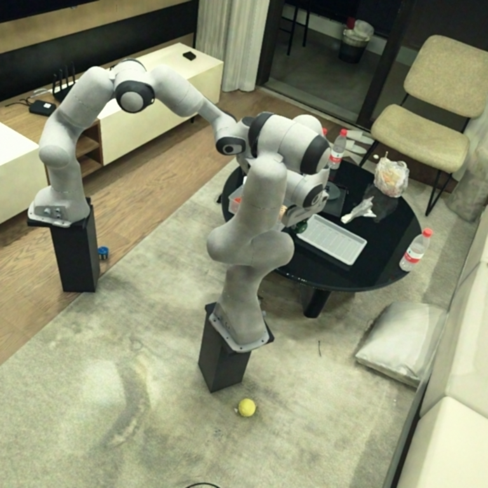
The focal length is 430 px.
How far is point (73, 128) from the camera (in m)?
1.48
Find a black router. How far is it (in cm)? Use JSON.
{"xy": [58, 94], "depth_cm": 231.7}
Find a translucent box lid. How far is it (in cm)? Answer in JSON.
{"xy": [341, 249], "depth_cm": 184.5}
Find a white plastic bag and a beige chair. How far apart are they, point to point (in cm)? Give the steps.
White plastic bag: pixel (393, 186), depth ≈ 212.5 cm
Beige chair: pixel (419, 138), depth ≈ 275.3 cm
Offset in the image plane ≈ 54.3 cm
Depth offset = 275.3 - 212.5 = 62.8 cm
Total distance = √(offset in the image plane² + depth offset²) = √(54.3² + 62.8²) = 83.0 cm
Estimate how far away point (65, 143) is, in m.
1.42
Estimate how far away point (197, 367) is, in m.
1.81
